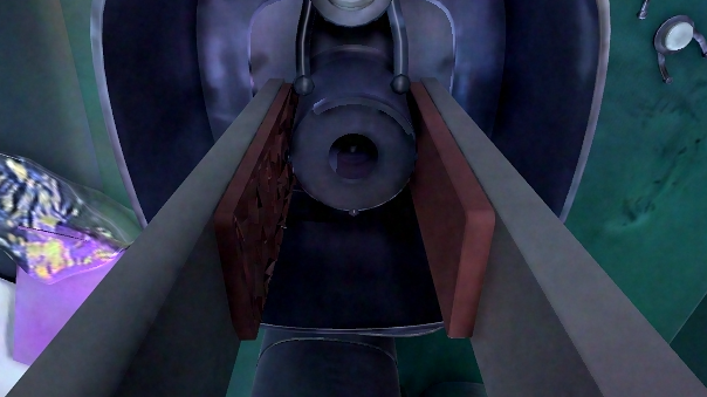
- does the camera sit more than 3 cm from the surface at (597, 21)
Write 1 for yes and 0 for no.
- 1
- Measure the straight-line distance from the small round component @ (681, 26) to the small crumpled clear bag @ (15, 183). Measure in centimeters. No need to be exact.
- 33 cm.
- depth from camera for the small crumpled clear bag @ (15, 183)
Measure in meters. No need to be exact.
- 0.22 m.
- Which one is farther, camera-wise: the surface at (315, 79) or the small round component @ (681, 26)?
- The small round component @ (681, 26).
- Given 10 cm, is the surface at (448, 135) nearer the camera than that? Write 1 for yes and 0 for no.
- 1
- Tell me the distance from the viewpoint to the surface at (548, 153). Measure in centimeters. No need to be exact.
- 8 cm.
